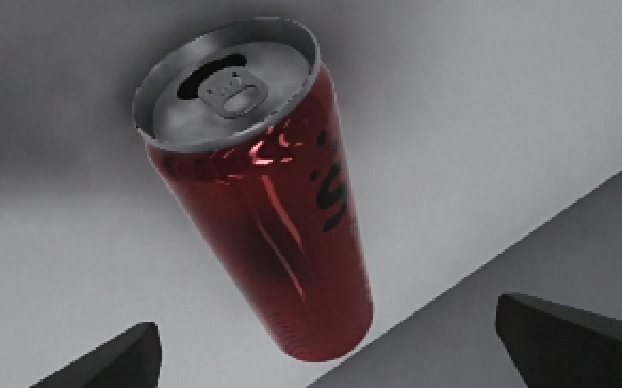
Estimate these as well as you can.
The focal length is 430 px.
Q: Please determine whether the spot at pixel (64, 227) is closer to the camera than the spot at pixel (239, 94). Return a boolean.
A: false
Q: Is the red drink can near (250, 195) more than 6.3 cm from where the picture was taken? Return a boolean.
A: true
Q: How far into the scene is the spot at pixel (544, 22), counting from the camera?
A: around 18.7 cm
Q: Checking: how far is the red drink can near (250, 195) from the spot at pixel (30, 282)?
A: around 13.9 cm
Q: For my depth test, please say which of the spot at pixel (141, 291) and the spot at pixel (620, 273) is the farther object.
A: the spot at pixel (620, 273)
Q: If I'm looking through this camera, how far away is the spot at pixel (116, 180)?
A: around 16.6 cm
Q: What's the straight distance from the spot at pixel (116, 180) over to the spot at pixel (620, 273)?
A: around 27.1 cm
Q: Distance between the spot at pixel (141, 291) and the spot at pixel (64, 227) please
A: around 5.7 cm
